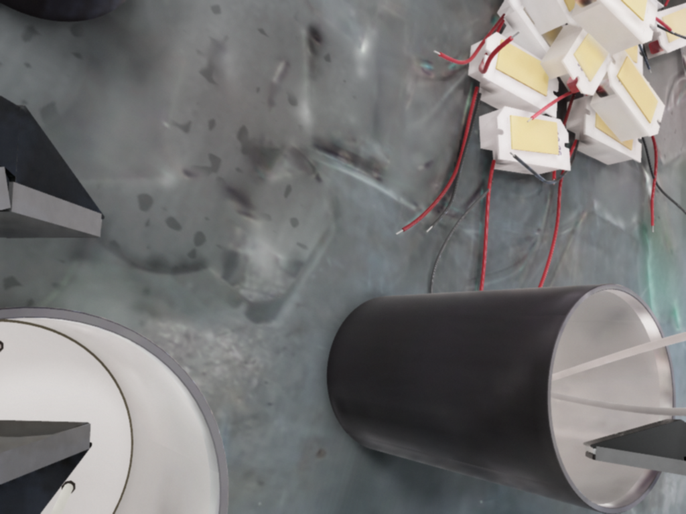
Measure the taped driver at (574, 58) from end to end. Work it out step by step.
Physical size ≈ 5.0 cm
Edges: (551, 44), (604, 76)
Size in pixels = √((604 - 551)² + (76 - 44)²) = 62 px
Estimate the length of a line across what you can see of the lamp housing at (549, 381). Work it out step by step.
Physical size ≈ 19.0 cm
Edges: (341, 324), (675, 416)
Size in pixels = √((675 - 341)² + (416 - 324)²) = 346 px
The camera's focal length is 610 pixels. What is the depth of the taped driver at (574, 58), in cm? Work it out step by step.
Depth = focal length × physical size / size in pixels = 610 × 5.0 / 62 = 49.2 cm
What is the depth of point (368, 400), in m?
0.36
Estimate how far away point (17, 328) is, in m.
0.22
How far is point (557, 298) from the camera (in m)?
0.28
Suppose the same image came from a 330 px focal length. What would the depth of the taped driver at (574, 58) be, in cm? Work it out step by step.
Depth = focal length × physical size / size in pixels = 330 × 5.0 / 62 = 26.6 cm
